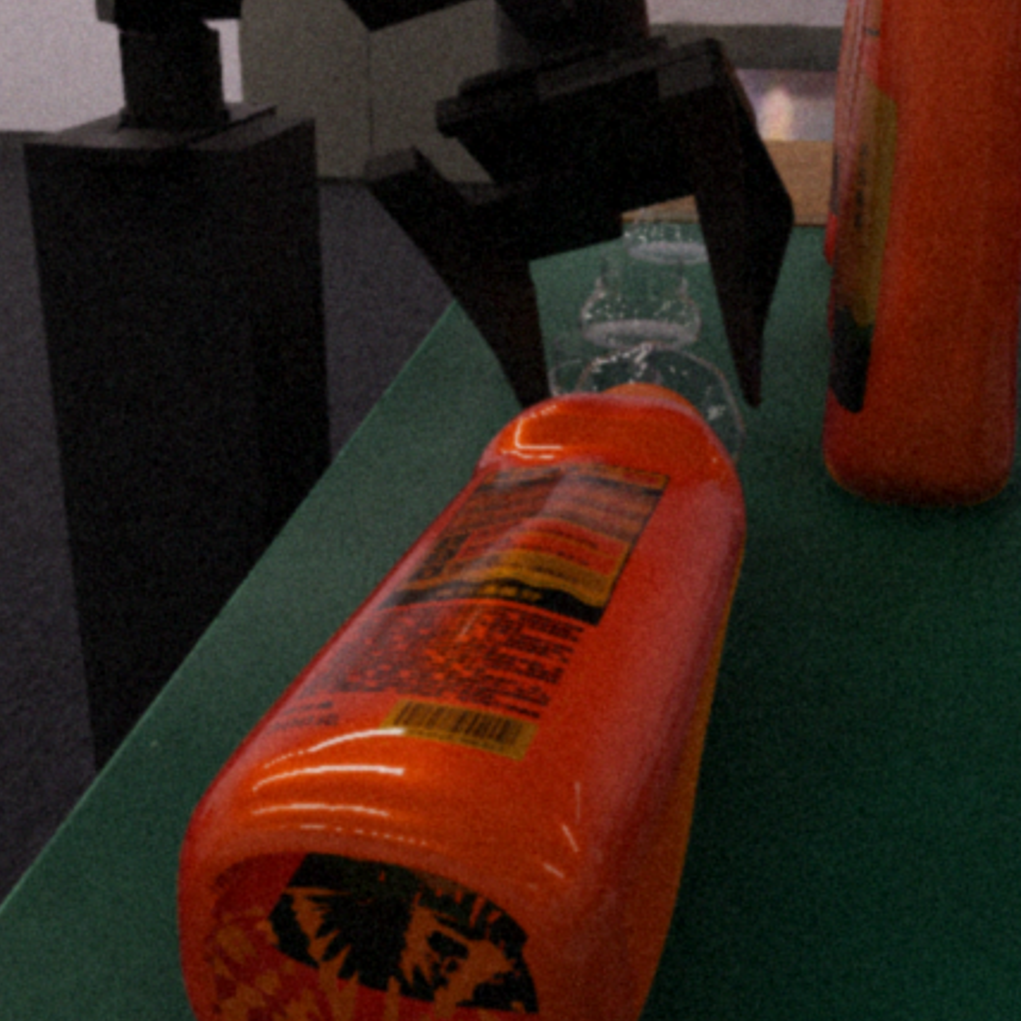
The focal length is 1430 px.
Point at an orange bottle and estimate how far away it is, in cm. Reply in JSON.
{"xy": [351, 969], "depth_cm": 24.3}
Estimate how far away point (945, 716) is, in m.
0.396
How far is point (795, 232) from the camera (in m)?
0.964
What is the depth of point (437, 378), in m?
0.670
